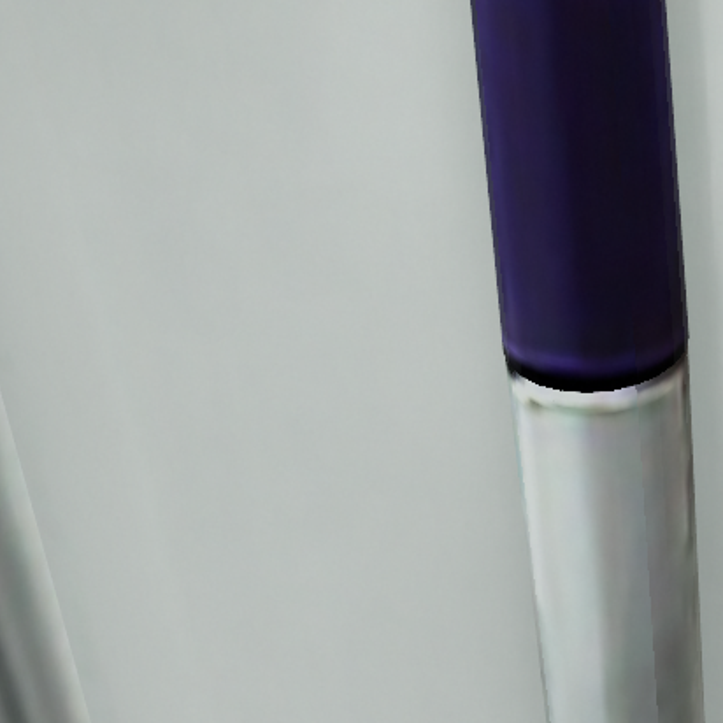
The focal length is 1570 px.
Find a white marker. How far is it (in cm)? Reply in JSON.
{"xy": [618, 467], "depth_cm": 10.7}
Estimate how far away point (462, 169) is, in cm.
11.4
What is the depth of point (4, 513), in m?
0.142
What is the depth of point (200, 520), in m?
0.140
